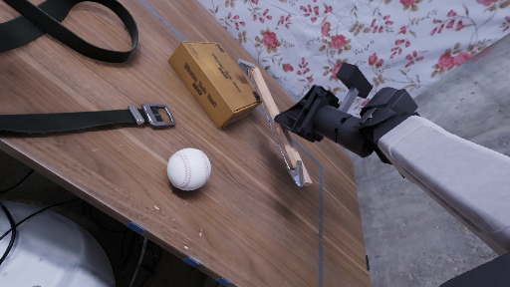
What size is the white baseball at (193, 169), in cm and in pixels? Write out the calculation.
Actual size ≈ 6.8 cm
Edges: (167, 169), (210, 169)
Size in the image = 210 − 167 = 43 px
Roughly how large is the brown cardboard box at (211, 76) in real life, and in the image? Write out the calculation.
Actual size ≈ 21.5 cm
Edges: (185, 40), (242, 117)
Size in the image = √((242 − 185)² + (117 − 40)²) = 96 px
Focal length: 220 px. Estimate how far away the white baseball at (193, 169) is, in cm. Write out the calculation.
Depth = focal length × actual size ÷ size in the image = 220 × 6.8 ÷ 43 = 34.8 cm
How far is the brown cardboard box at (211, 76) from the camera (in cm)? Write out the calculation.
Depth = focal length × actual size ÷ size in the image = 220 × 21.5 ÷ 96 = 49.3 cm
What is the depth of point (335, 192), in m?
0.763
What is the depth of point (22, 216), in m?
0.597
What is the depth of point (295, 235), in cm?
52.3
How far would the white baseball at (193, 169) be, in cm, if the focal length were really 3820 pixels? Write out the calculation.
Depth = focal length × actual size ÷ size in the image = 3820 × 6.8 ÷ 43 = 604.1 cm
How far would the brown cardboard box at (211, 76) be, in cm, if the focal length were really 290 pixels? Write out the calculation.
Depth = focal length × actual size ÷ size in the image = 290 × 21.5 ÷ 96 = 64.9 cm
